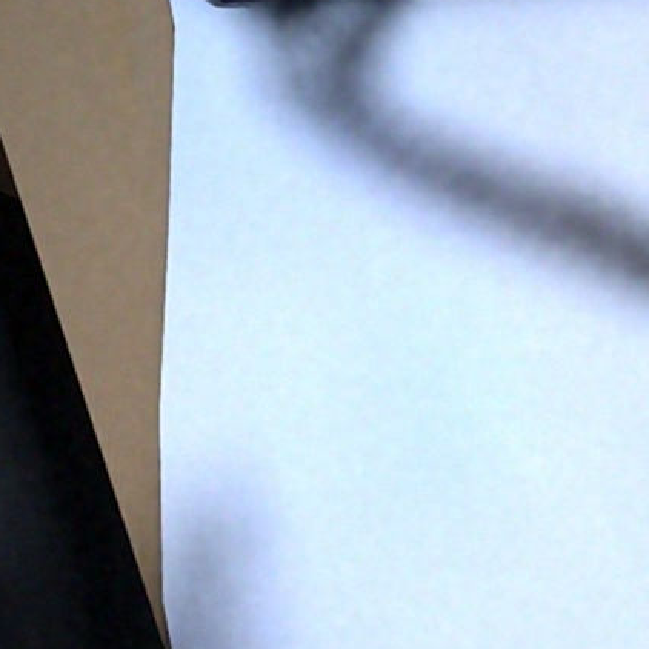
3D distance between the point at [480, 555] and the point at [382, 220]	0.09 m
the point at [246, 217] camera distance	0.32 m
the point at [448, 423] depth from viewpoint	0.31 m
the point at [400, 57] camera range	0.32 m
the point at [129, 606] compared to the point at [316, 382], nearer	the point at [316, 382]
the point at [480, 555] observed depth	0.30 m
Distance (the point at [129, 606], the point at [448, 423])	0.41 m
